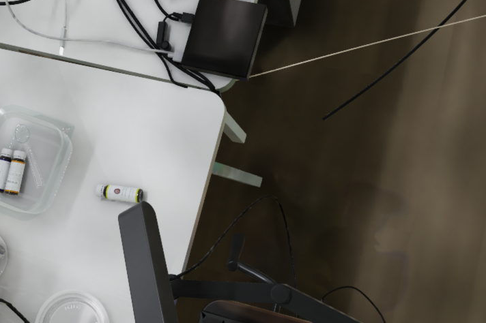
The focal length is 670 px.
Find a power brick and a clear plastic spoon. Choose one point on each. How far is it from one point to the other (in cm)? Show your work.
Power brick: pixel (237, 29), depth ≈ 112.0 cm
Clear plastic spoon: pixel (18, 133), depth ≈ 120.9 cm
Offset in the image plane ≈ 42.1 cm
Depth offset = 120.9 - 112.0 = 8.9 cm
Total distance = √(offset in the image plane² + depth offset²) = √(42.1² + 8.9²) = 43.0 cm
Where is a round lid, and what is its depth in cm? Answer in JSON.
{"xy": [85, 306], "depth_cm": 111.6}
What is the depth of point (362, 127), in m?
1.770
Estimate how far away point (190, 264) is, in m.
1.814
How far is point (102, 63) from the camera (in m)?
1.202
